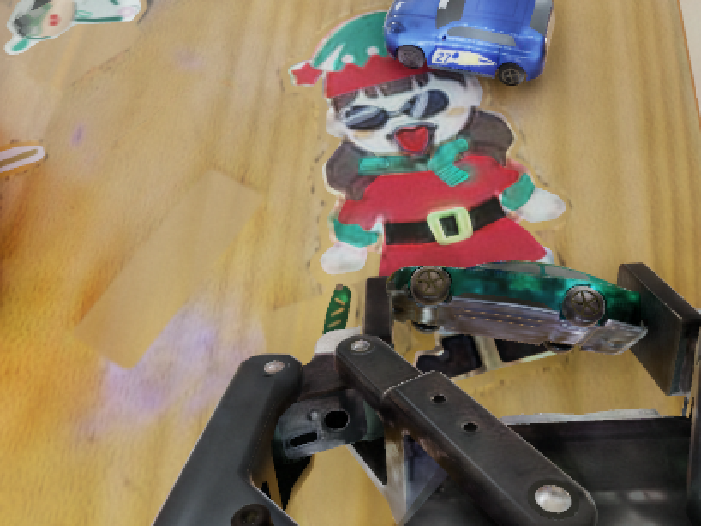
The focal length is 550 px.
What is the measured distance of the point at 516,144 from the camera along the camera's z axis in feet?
0.692

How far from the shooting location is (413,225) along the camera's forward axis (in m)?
0.202

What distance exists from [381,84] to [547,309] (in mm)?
131

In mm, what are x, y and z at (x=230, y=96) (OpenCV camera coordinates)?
(-48, -69, 239)

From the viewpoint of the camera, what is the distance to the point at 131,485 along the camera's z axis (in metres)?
0.175

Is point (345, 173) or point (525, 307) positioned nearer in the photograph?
point (525, 307)

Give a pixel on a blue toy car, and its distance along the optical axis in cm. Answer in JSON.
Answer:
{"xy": [477, 35], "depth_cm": 21.1}

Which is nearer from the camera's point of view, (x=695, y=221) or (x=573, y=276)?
(x=573, y=276)

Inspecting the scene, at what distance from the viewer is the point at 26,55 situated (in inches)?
10.38

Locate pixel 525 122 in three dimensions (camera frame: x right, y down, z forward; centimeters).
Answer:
(7.0, -5.5, 21.5)

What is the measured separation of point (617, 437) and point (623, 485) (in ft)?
0.037

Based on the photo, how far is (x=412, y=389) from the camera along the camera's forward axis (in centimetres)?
9.7

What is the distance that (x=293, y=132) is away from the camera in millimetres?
227

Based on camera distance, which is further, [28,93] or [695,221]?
[28,93]

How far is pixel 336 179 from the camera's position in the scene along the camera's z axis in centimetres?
21.4

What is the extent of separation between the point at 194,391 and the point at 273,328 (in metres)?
0.033

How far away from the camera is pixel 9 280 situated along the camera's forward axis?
21.4 cm

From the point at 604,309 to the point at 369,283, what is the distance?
63 mm
